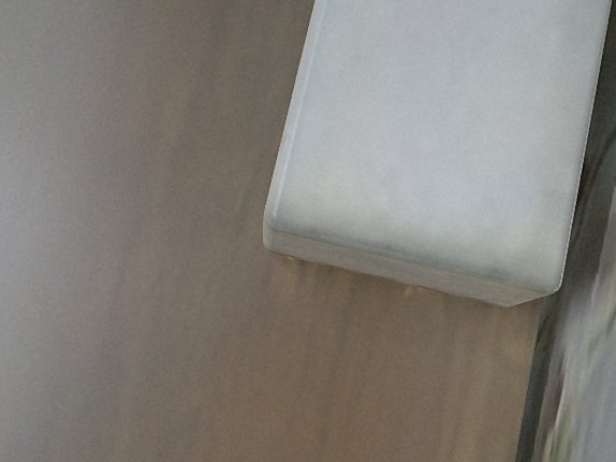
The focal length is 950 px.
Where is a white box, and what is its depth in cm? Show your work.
Pixel: (419, 131)
Edge pixels: (299, 64), (591, 116)
Size in the image = √((591 − 299)² + (116 − 64)²) = 297 px
True size ≈ 6.9 cm
Depth = focal length × true size ÷ size in the image = 950 × 6.9 ÷ 297 = 22.1 cm
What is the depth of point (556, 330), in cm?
28.1
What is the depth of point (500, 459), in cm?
25.3
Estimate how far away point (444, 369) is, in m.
0.256
